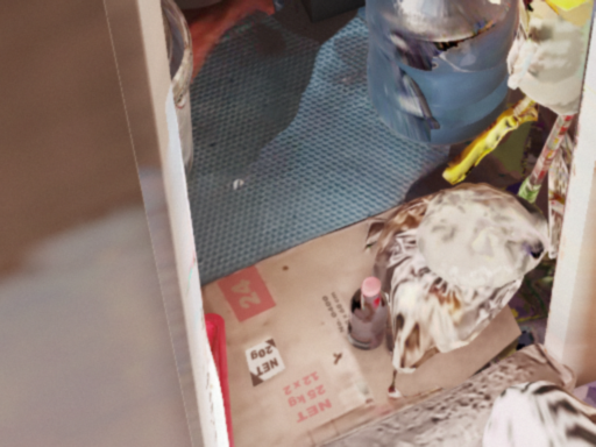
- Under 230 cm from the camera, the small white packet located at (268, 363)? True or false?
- false
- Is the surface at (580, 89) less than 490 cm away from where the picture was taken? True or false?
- true
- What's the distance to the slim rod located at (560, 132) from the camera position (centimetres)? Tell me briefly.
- 325 cm from the camera.
